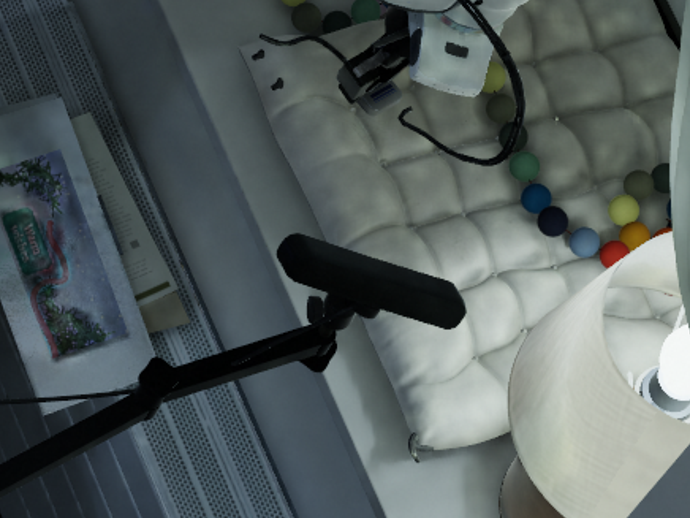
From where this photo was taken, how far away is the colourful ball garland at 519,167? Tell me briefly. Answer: 12.3 ft or so.
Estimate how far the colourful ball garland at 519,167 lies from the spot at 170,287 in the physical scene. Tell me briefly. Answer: Close to 1.2 ft.
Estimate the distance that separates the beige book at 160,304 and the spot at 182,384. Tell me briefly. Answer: Looks like 2.0 ft.
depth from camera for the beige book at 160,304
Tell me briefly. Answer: Around 12.7 ft.
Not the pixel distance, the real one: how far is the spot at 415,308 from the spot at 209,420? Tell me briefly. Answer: About 2.1 ft apart.
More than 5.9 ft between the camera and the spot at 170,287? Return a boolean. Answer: true
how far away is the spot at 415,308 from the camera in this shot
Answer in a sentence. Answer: I'd estimate 10.7 ft.
